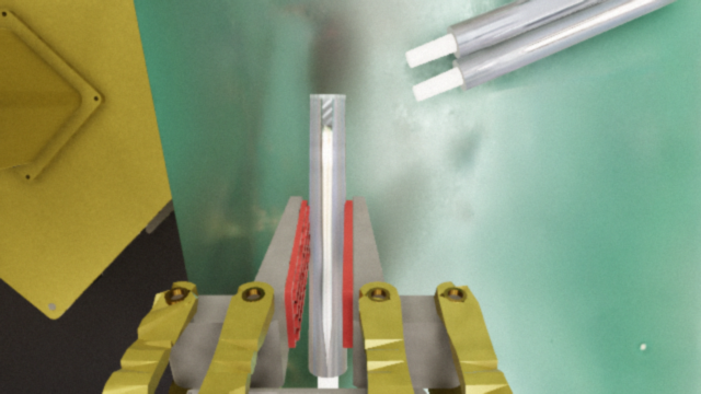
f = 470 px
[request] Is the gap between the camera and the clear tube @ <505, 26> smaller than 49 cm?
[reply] Yes.
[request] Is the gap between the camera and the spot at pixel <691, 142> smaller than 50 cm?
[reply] Yes.
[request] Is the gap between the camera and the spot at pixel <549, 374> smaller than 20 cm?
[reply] No.
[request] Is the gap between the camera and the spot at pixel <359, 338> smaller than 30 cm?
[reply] Yes.
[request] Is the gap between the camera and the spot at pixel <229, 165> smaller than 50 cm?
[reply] Yes.
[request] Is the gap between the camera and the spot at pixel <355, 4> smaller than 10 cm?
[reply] No.
